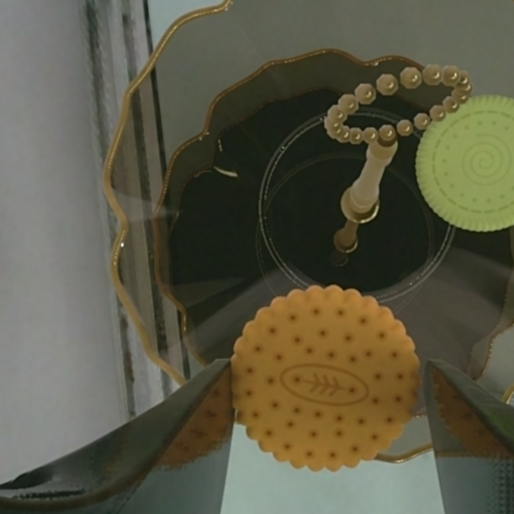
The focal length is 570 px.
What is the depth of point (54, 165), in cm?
41.6
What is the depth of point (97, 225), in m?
0.485
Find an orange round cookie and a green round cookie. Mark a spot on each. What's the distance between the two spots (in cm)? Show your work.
Orange round cookie: at (343, 362), depth ≈ 14.1 cm
Green round cookie: at (494, 160), depth ≈ 19.6 cm
Offset in the image plane ≈ 8.0 cm
Depth offset = 19.6 - 14.1 = 5.5 cm
Straight-line distance = sqrt(offset in the image plane^2 + depth offset^2) = sqrt(8.0^2 + 5.5^2) = 9.7 cm
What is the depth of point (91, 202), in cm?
47.8
